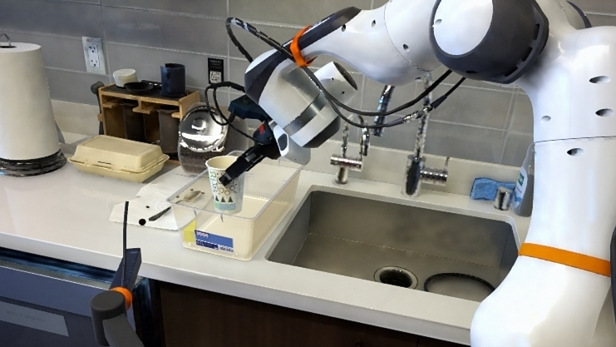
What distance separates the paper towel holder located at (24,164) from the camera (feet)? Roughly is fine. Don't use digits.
four feet
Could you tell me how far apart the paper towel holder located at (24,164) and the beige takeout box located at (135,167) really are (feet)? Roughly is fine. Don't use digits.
one foot
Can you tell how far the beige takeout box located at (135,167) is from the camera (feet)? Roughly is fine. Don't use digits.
four feet
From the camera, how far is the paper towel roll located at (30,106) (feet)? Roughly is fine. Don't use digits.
four feet
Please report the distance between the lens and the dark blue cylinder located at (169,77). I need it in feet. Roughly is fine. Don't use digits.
four feet
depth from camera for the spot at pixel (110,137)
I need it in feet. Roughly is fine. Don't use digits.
five feet
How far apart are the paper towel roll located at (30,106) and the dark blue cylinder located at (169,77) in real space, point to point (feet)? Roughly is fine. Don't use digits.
one foot
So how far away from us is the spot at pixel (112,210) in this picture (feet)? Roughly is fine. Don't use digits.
four feet
